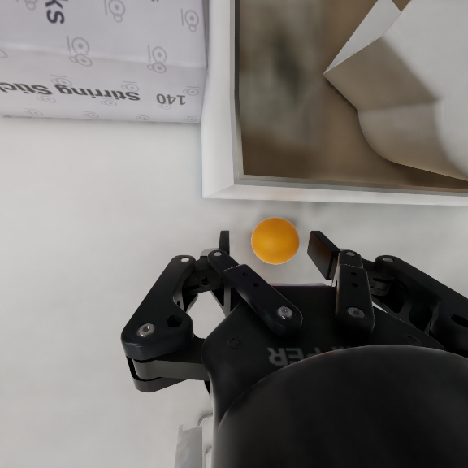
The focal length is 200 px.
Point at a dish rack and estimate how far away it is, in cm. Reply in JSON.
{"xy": [185, 439], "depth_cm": 14.4}
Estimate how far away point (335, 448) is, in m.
0.029
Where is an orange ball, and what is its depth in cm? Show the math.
Position in the image: (272, 248)
Edge pixels: (258, 257), (292, 224)
Size in the image = √((292 - 258)² + (257 - 224)²) = 47 px
Physical size ≈ 3.7 cm
Depth = focal length × physical size / size in the image = 200 × 3.7 / 47 = 15.7 cm
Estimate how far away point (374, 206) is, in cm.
21.4
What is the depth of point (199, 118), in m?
0.162
